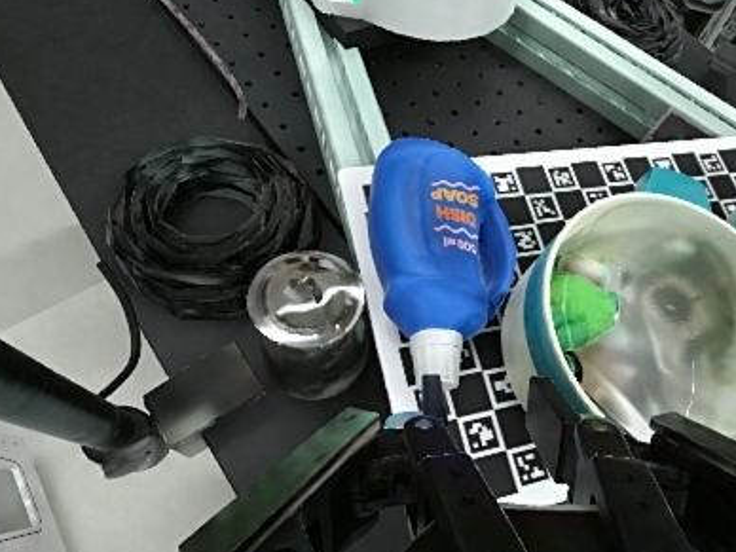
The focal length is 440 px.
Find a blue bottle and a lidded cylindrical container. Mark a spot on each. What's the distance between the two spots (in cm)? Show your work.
Blue bottle: pixel (414, 213), depth ~ 20.8 cm
Lidded cylindrical container: pixel (279, 304), depth ~ 20.9 cm
Gap across the image ~ 7.7 cm
Depth gap = 20.9 - 20.8 = 0.1 cm
Total distance = sqrt(gap across the image**2 + depth gap**2) = sqrt(7.7**2 + 0.1**2) = 7.7 cm
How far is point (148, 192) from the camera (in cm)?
27.7
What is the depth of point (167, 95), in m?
0.343
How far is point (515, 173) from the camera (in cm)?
27.5
